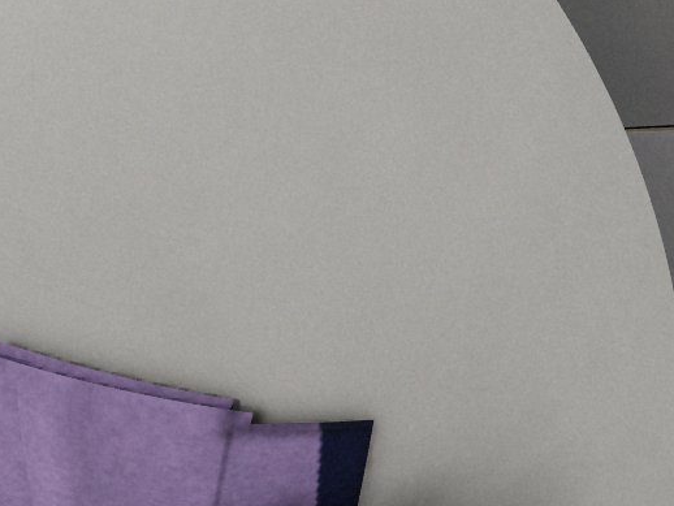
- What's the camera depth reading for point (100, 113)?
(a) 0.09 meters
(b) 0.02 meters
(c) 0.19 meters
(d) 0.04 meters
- a
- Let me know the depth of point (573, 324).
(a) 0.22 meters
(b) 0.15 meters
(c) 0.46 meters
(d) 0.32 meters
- b
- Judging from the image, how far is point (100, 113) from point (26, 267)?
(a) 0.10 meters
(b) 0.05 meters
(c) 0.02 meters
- b
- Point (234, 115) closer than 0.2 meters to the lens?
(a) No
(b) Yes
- b
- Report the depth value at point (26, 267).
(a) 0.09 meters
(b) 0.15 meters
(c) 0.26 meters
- a
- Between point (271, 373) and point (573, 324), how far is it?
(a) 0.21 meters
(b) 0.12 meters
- b
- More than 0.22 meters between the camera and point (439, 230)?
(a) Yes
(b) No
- b
